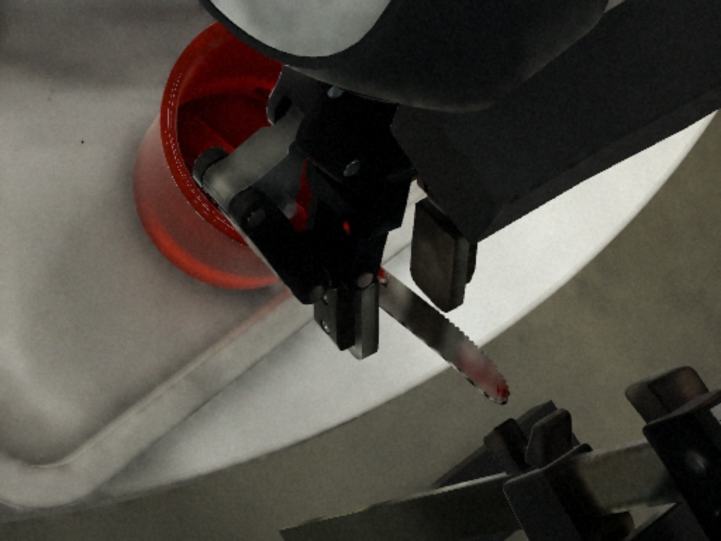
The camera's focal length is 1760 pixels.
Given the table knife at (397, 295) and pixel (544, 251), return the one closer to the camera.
the table knife at (397, 295)
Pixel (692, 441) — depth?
around 17.9 inches
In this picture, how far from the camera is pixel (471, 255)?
around 22.6 inches
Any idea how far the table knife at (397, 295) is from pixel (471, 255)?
around 1.1 inches
